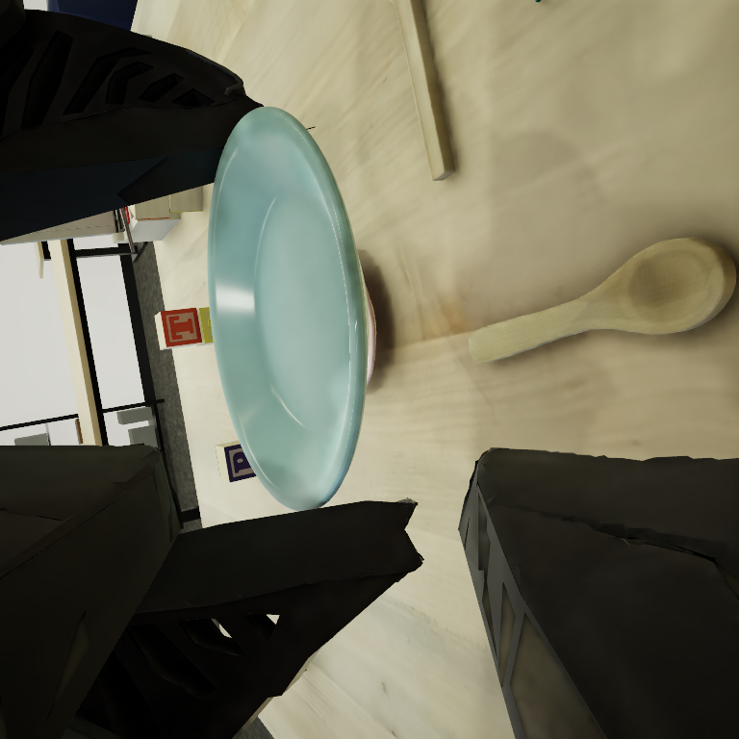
The distance separating the letter block @ column 170, row 331 and the wooden spoon @ column 702, row 275 is roughly 441 mm.
The distance separating the blue plate @ column 310, row 302 and point column 240, row 9 is roughly 385 mm.
The distance separating point column 688, row 421 and point column 492, row 510 is roughly 145 mm.
The distance separating point column 463, row 598 and point column 404, row 558 is roughly 206 mm.
The distance separating point column 449, row 710 and point column 549, row 123 is roughly 276 mm.
In this photo, of the blue plate @ column 310, row 302 and the letter block @ column 170, row 331, the more distant one is the letter block.
